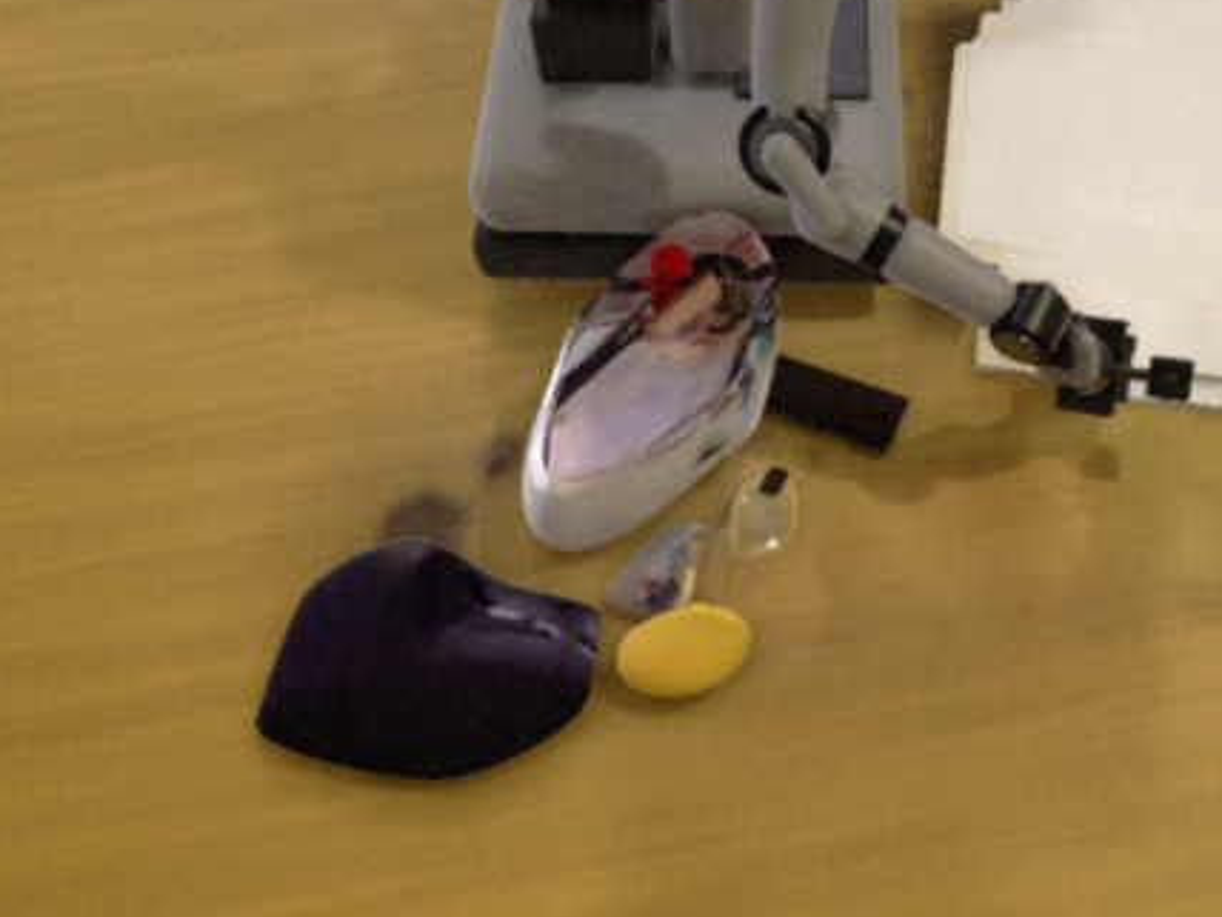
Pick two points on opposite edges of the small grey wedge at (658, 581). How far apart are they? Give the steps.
Real span ≈ 12.5 cm
Opposite edges: (628, 616), (705, 527)
Apparent span = √((705 - 628)² + (616 - 527)²) = 118 px
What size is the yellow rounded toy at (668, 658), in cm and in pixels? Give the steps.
Real span ≈ 13.2 cm
Opposite edges: (625, 680), (745, 620)
Apparent span = √((745 - 625)² + (680 - 620)²) = 134 px
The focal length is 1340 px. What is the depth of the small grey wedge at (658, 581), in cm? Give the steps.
Distance from the camera = focal length · real span / apparent span = 1340 · 12.5 / 118 = 141.9 cm
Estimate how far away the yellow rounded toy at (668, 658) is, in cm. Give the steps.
Distance from the camera = focal length · real span / apparent span = 1340 · 13.2 / 134 = 132.0 cm
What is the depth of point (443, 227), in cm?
165.1
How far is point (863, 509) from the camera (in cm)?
143.8
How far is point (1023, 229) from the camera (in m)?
1.619
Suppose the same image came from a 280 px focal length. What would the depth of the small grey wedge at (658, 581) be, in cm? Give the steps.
Distance from the camera = focal length · real span / apparent span = 280 · 12.5 / 118 = 29.7 cm
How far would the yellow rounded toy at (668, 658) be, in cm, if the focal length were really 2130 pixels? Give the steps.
Distance from the camera = focal length · real span / apparent span = 2130 · 13.2 / 134 = 209.8 cm
